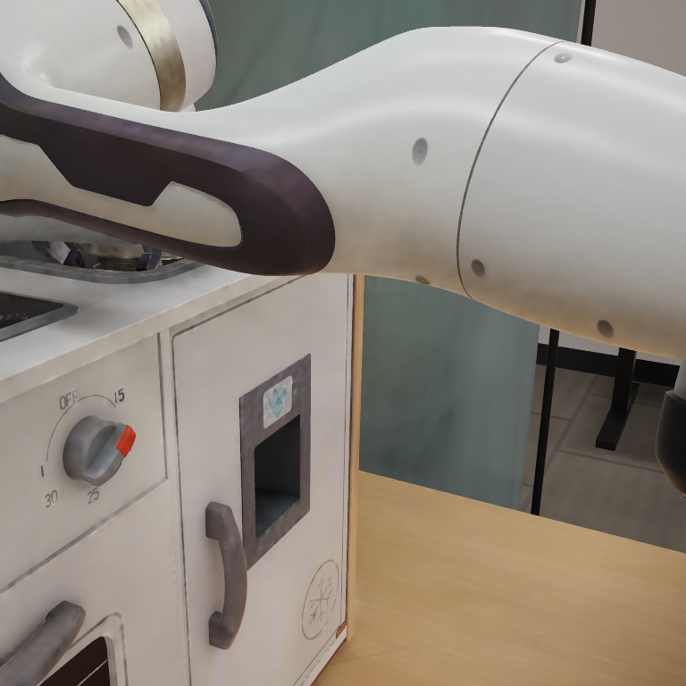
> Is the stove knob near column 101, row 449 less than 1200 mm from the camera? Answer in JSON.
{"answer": true}
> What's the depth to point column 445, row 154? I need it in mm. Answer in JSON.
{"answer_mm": 310}
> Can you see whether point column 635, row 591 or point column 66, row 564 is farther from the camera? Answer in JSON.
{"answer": "point column 635, row 591"}
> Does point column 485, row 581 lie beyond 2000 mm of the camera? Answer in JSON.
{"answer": false}
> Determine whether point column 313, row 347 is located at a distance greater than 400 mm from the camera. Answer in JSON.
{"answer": true}
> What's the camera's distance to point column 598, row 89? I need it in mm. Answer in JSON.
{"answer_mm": 294}
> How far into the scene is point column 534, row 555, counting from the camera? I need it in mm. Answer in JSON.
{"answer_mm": 1120}
